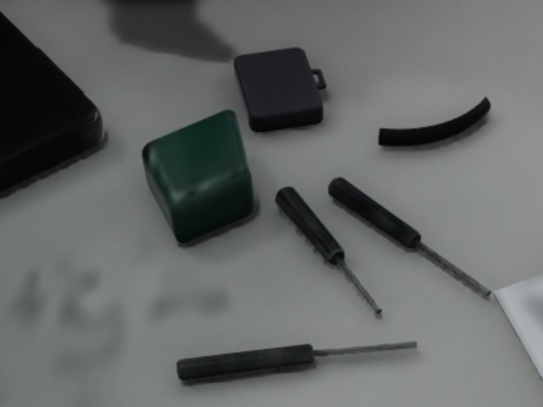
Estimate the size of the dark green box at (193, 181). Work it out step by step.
Real size ≈ 3.8 cm
Opposite edges: (153, 198), (247, 159)
Size in pixels = √((247 - 153)² + (198 - 159)²) = 102 px
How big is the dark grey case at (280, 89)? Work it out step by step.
Real size ≈ 3.5 cm
Opposite edges: (240, 95), (325, 83)
Size in pixels = √((325 - 240)² + (95 - 83)²) = 86 px
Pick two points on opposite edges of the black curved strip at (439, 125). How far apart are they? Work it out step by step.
Real size ≈ 4.7 cm
Opposite edges: (379, 144), (489, 111)
Size in pixels = √((489 - 379)² + (144 - 111)²) = 115 px
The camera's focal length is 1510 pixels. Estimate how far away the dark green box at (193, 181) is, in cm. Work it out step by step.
Depth = focal length × real size / size in pixels = 1510 × 3.8 / 102 = 56.3 cm
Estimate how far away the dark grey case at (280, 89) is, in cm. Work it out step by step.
Depth = focal length × real size / size in pixels = 1510 × 3.5 / 86 = 61.5 cm
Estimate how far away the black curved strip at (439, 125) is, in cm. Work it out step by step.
Depth = focal length × real size / size in pixels = 1510 × 4.7 / 115 = 61.7 cm
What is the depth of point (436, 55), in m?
0.630
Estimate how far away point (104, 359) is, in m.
0.510
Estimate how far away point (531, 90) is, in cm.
61.1
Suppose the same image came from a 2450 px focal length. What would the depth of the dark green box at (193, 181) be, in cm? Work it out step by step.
Depth = focal length × real size / size in pixels = 2450 × 3.8 / 102 = 91.3 cm
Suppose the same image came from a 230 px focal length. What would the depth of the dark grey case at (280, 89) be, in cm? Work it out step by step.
Depth = focal length × real size / size in pixels = 230 × 3.5 / 86 = 9.4 cm
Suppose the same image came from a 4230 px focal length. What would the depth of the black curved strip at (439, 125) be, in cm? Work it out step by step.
Depth = focal length × real size / size in pixels = 4230 × 4.7 / 115 = 172.9 cm
